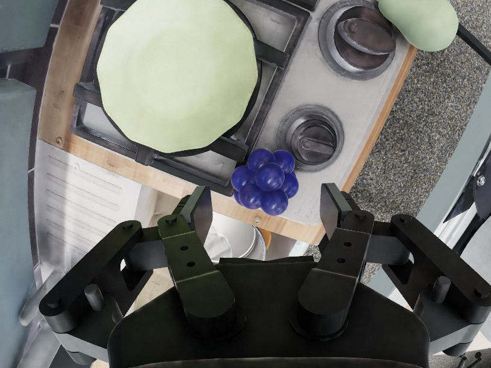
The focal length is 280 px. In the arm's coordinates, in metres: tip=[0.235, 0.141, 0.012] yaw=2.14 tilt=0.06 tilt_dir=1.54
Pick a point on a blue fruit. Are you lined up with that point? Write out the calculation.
Blue fruit: at (265, 168)
Spot straight below the gripper: (264, 190)
Error right in the picture ≈ 0.001 m
Error up in the picture ≈ 0.015 m
Picture right, in the arm's axes = (cos(yaw), sin(yaw)) = (cos(2.14), sin(2.14)) = (-0.539, 0.842)
Picture up, in the arm's axes = (-sin(yaw), cos(yaw)) = (-0.842, -0.539)
Move = error right × picture right + error up × picture up = 0.001 × (-0.539, 0.842) + 0.015 × (-0.842, -0.539) = (-0.013, -0.007) m
Target = tip + move = (0.235, 0.141) + (-0.013, -0.007) = (0.222, 0.134) m
Distance to move = √((-0.013)² + (-0.007)²) = 0.015 m
Lined up (within 0.02 m)? 0.015 < 0.02, so yes
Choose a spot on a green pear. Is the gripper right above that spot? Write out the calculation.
Green pear: at (433, 23)
Spot straight below the gripper: (264, 190)
Error right in the picture ≈ 0.103 m
Error up in the picture ≈ 0.106 m
Picture right, in the arm's axes = (cos(yaw), sin(yaw)) = (cos(2.14), sin(2.14)) = (-0.539, 0.842)
Picture up, in the arm's axes = (-sin(yaw), cos(yaw)) = (-0.842, -0.539)
Move = error right × picture right + error up × picture up = 0.103 × (-0.539, 0.842) + 0.106 × (-0.842, -0.539) = (-0.145, 0.030) m
Target = tip + move = (0.235, 0.141) + (-0.145, 0.030) = (0.090, 0.171) m
Distance to move = √((-0.145)² + 0.030²) = 0.148 m
Lined up (within 0.02 m)? 0.148 ≥ 0.02, so no
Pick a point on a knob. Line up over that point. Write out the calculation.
Knob: at (353, 46)
Spot straight below the gripper: (264, 190)
Error right in the picture ≈ 0.060 m
Error up in the picture ≈ 0.088 m
Picture right, in the arm's axes = (cos(yaw), sin(yaw)) = (cos(2.14), sin(2.14)) = (-0.539, 0.842)
Picture up, in the arm's axes = (-sin(yaw), cos(yaw)) = (-0.842, -0.539)
Move = error right × picture right + error up × picture up = 0.060 × (-0.539, 0.842) + 0.088 × (-0.842, -0.539) = (-0.106, 0.003) m
Target = tip + move = (0.235, 0.141) + (-0.106, 0.003) = (0.129, 0.144) m
Distance to move = √((-0.106)² + 0.003²) = 0.106 m
Lined up already (within 0.02 m)? 0.106 ≥ 0.02, so no
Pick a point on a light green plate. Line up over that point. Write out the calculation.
Light green plate: at (151, 77)
Spot straight below the gripper: (264, 190)
Error right in the picture ≈ -0.066 m
Error up in the picture ≈ 0.072 m
Picture right, in the arm's axes = (cos(yaw), sin(yaw)) = (cos(2.14), sin(2.14)) = (-0.539, 0.842)
Picture up, in the arm's axes = (-sin(yaw), cos(yaw)) = (-0.842, -0.539)
Move = error right × picture right + error up × picture up = -0.066 × (-0.539, 0.842) + 0.072 × (-0.842, -0.539) = (-0.025, -0.094) m
Target = tip + move = (0.235, 0.141) + (-0.025, -0.094) = (0.210, 0.047) m
Distance to move = √((-0.025)² + (-0.094)²) = 0.097 m
Lined up already (within 0.02 m)? 0.097 ≥ 0.02, so no
